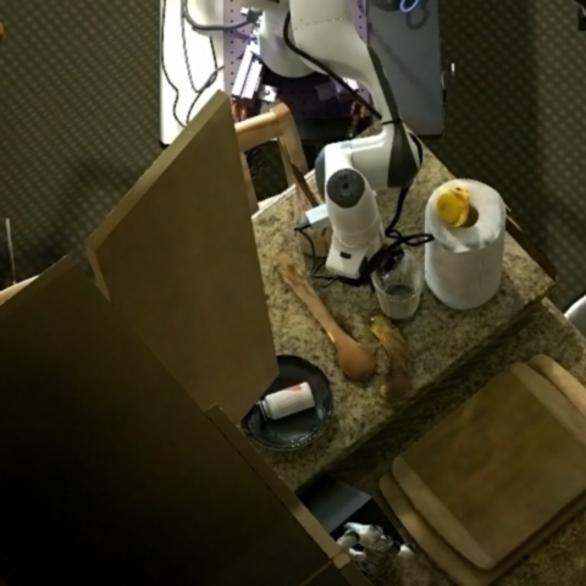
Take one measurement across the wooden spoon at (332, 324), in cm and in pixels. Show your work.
Real span ≈ 30.1 cm
Endpoints: (285, 254), (367, 377)
Span in the image = √((367 − 285)² + (377 − 254)²) = 148 px
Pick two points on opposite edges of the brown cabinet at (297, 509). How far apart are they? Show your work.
Real span ≈ 26.0 cm
Endpoints: (210, 407), (346, 566)
Span in the image = √((346 − 210)² + (566 − 407)²) = 209 px
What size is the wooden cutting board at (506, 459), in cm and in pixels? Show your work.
Real span ≈ 36.6 cm
Endpoints: (429, 525), (572, 405)
Span in the image = √((572 − 429)² + (525 − 405)²) = 187 px
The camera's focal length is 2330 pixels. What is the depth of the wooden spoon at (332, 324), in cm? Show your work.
Depth = focal length × real span ÷ span in the image = 2330 × 30.1 ÷ 148 = 473.9 cm
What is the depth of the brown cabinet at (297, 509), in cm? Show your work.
Depth = focal length × real span ÷ span in the image = 2330 × 26.0 ÷ 209 = 289.9 cm
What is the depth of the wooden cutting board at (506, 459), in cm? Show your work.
Depth = focal length × real span ÷ span in the image = 2330 × 36.6 ÷ 187 = 456.0 cm
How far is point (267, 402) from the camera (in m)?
4.365
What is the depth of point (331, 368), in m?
4.447
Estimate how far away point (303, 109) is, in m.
4.894
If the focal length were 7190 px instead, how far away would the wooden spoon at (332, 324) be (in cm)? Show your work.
Depth = focal length × real span ÷ span in the image = 7190 × 30.1 ÷ 148 = 1462.3 cm
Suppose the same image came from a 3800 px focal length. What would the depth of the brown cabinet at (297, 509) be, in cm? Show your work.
Depth = focal length × real span ÷ span in the image = 3800 × 26.0 ÷ 209 = 472.7 cm
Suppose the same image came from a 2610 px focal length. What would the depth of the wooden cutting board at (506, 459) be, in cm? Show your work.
Depth = focal length × real span ÷ span in the image = 2610 × 36.6 ÷ 187 = 510.8 cm
